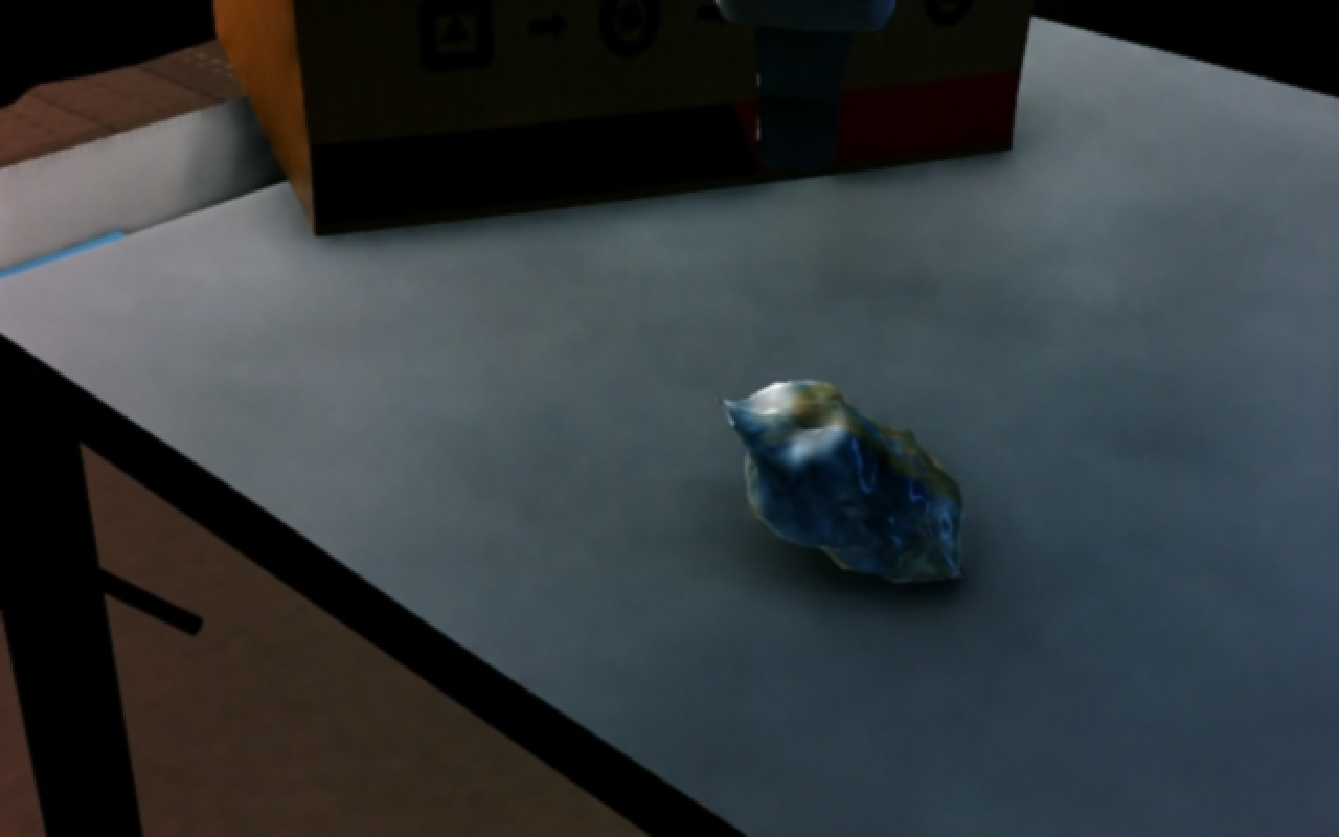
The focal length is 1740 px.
Prompt: width of the crumpled bag? Use cm.
Response: roughly 3.6 cm

Prompt: From where this photo was taken, how far away is the crumpled bag? Use cm.
Response: I'd say 41.6 cm.

Prompt: I need the length of the crumpled bag. Use cm.
Response: Roughly 6.4 cm.

